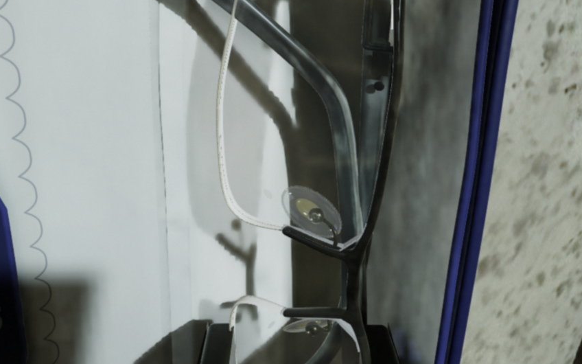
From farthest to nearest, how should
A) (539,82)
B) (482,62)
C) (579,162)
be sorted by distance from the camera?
(579,162)
(539,82)
(482,62)

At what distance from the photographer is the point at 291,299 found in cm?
17.2

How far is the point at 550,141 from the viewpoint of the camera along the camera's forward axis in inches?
8.27

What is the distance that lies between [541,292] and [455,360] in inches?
5.01

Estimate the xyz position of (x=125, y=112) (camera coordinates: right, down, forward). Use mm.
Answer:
(-35, -15, 133)

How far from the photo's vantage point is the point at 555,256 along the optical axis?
236mm

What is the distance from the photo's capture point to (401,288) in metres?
0.149

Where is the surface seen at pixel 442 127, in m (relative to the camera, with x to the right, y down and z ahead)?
(0.030, -0.011, 0.123)

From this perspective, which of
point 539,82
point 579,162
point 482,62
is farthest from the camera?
point 579,162

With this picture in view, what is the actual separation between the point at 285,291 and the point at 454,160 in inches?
2.71

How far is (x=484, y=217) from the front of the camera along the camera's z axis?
11.7cm

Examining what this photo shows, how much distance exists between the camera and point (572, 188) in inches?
8.88

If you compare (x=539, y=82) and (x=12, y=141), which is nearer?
(x=12, y=141)

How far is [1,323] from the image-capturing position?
0.133 metres

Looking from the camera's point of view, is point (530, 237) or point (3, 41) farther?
point (530, 237)

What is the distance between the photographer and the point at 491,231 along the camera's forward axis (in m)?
0.212

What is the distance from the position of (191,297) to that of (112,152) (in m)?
0.043

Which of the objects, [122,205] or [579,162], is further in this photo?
[579,162]

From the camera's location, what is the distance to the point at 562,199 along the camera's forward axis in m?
0.225

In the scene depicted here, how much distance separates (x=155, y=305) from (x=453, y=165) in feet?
0.262

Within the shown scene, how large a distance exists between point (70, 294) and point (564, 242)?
0.586ft

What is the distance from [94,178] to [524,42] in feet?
0.426

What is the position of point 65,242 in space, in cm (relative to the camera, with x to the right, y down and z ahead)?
(-4.9, 1.3, 13.7)
